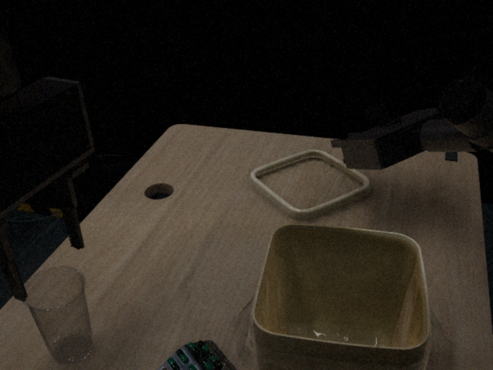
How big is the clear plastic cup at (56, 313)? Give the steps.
Real size ≈ 11.0 cm
Edge pixels: (51, 267), (63, 363)
Apparent size = √((63 - 51)² + (363 - 267)²) = 97 px
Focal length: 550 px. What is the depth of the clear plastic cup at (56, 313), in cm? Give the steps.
Depth = focal length × real size / apparent size = 550 × 11.0 / 97 = 62.4 cm
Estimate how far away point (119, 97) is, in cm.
209.1
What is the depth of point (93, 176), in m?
2.188
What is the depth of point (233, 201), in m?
0.898
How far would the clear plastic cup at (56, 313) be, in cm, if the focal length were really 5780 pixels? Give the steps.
Depth = focal length × real size / apparent size = 5780 × 11.0 / 97 = 655.5 cm
